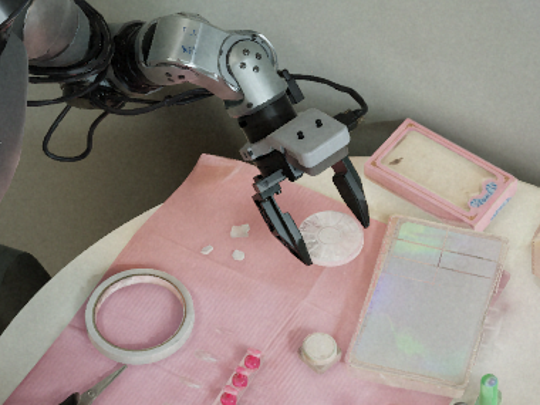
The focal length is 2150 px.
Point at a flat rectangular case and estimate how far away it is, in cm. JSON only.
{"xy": [429, 348], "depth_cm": 184.0}
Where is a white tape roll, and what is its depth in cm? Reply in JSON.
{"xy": [189, 316], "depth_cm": 188.7}
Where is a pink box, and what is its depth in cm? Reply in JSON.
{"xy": [429, 174], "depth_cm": 198.1}
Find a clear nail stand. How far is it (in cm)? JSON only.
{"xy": [255, 357], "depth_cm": 184.8}
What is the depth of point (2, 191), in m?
1.744
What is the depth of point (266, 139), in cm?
183.7
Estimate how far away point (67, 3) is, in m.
1.800
